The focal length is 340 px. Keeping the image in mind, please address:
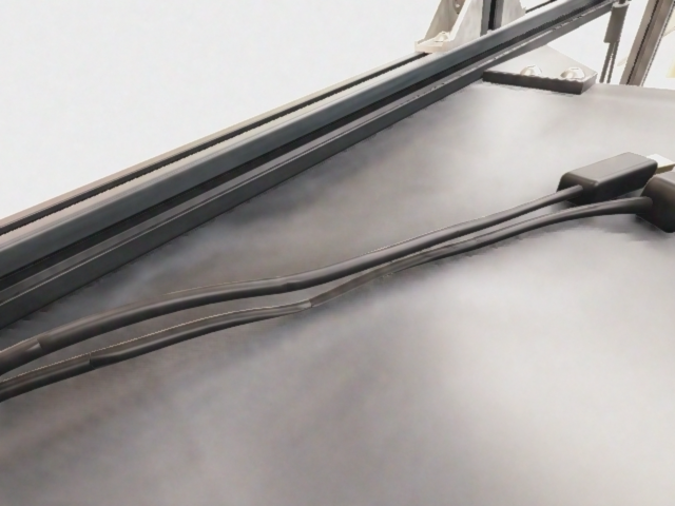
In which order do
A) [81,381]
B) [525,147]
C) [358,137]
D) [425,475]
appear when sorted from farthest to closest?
[358,137]
[525,147]
[81,381]
[425,475]

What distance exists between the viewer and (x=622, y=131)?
11.8 centimetres

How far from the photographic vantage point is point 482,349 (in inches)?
2.54

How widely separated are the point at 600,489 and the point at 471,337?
0.090 feet

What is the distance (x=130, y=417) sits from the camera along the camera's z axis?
65 millimetres

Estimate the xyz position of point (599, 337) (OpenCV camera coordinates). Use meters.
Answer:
(0.048, 0.016, 0.063)

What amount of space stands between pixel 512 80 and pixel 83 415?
205mm

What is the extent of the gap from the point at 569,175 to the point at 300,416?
3.44 inches

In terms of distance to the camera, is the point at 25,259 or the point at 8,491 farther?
the point at 25,259

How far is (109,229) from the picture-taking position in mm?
101

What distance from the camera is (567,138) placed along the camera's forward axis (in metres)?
0.120

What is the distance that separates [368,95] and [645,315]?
0.113 m

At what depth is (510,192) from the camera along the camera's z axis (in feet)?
0.332

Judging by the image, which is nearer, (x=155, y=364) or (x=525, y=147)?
(x=155, y=364)

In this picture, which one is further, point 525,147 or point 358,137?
point 358,137

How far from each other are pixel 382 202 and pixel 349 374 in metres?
0.059

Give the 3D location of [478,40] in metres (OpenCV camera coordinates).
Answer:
(0.068, -0.103, 0.166)

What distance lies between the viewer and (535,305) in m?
0.070

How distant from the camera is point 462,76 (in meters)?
0.169

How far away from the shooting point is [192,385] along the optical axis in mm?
68

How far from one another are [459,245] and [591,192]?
3.7cm

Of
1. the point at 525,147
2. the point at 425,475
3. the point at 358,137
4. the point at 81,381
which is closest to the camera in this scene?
the point at 425,475

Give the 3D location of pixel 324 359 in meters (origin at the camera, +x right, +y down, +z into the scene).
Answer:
(-0.003, 0.021, 0.068)
